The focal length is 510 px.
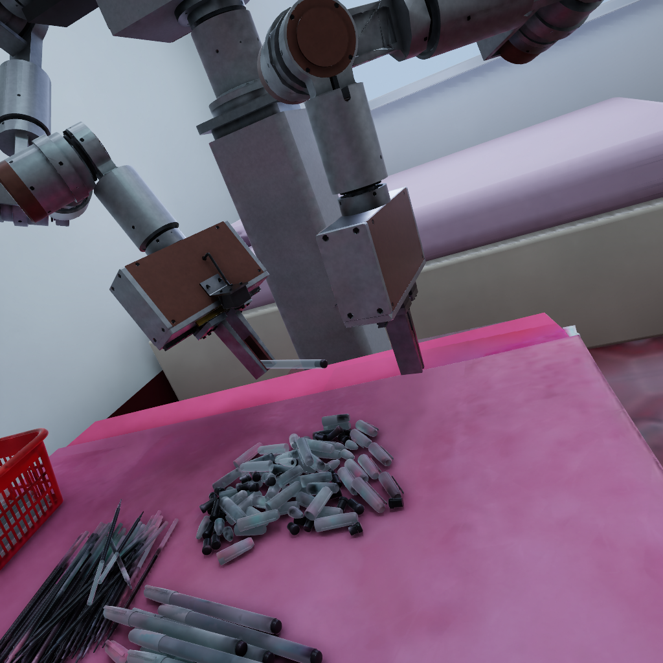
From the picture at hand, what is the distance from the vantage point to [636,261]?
1.395 metres

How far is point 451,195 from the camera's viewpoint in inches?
61.45

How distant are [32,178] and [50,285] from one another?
1.377 m

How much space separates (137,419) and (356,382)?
39.3 centimetres

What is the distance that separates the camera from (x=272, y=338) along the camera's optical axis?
1834 mm

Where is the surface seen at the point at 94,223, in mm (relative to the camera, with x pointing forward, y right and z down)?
(1959, -911, -414)

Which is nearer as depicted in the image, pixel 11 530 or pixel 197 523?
pixel 197 523

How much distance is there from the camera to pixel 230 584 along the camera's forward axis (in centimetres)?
40.7

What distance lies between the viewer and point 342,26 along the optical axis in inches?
16.05

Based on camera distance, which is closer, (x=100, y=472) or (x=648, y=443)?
(x=100, y=472)

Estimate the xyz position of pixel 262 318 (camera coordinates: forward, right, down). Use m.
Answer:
(1.811, -0.245, -0.045)

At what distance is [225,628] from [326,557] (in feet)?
0.286

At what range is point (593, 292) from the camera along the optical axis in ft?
4.795

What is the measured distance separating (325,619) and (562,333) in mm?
414

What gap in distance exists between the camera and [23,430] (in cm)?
153.7

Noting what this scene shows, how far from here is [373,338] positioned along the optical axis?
3.097 ft

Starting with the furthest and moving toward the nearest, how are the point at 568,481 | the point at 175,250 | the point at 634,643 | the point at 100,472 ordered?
1. the point at 100,472
2. the point at 175,250
3. the point at 568,481
4. the point at 634,643
